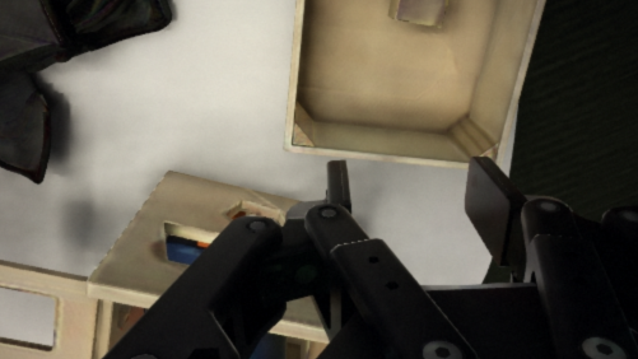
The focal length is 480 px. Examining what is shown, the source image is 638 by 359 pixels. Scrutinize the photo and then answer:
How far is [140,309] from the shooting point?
0.321 m

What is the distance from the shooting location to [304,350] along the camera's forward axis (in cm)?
38.1

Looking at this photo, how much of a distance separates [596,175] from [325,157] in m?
1.065

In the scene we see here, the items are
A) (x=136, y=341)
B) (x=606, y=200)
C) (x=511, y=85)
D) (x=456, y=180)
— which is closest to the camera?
(x=136, y=341)

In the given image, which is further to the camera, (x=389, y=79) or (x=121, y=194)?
(x=121, y=194)

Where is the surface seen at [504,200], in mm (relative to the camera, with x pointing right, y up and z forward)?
(53, -6, 136)

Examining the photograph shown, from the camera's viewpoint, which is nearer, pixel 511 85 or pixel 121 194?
pixel 511 85

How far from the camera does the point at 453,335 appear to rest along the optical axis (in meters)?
0.077

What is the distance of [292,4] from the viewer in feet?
1.014

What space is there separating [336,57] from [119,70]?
5.76 inches

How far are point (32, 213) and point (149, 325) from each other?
32.9 centimetres

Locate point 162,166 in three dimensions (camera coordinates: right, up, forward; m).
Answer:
(-0.114, 0.010, 0.349)

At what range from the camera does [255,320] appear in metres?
0.121

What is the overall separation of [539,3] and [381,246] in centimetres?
21.5

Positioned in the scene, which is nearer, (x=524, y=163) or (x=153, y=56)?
(x=153, y=56)

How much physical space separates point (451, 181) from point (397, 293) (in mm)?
287

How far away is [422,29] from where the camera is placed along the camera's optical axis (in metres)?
0.313

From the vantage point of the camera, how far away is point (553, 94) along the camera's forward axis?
3.585ft

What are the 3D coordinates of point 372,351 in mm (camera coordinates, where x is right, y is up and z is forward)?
(9, -30, 84)

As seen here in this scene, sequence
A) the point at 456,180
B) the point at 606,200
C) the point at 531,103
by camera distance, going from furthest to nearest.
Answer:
the point at 606,200 → the point at 531,103 → the point at 456,180

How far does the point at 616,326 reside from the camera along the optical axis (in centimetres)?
7.8

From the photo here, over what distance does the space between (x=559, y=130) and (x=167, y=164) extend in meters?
1.036

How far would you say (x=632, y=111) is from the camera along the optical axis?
1113 mm
